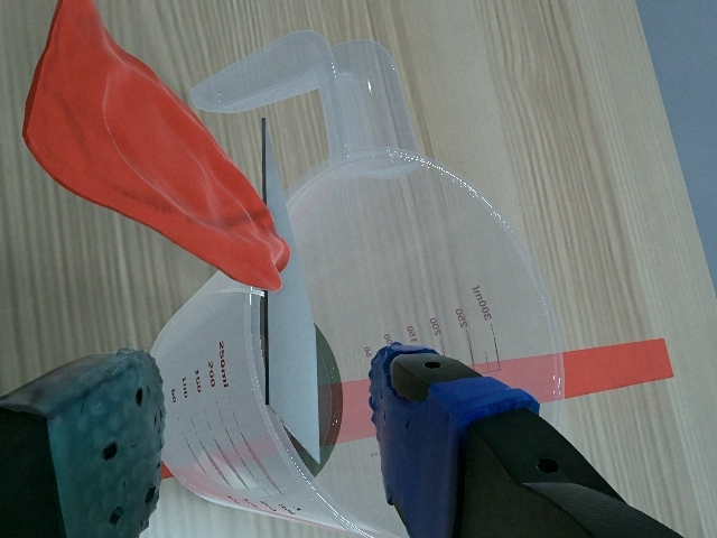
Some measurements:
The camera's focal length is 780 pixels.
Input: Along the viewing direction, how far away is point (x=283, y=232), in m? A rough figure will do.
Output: Point (x=283, y=232) sits about 0.15 metres away.
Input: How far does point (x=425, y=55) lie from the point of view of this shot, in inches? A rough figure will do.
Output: Somewhere near 13 inches.
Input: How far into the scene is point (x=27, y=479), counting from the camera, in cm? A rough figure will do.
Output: Point (x=27, y=479) sits about 8 centimetres away.
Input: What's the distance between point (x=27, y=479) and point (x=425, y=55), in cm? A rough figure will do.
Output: Around 29 centimetres, point to point.
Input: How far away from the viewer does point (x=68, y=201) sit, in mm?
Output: About 228 millimetres from the camera.
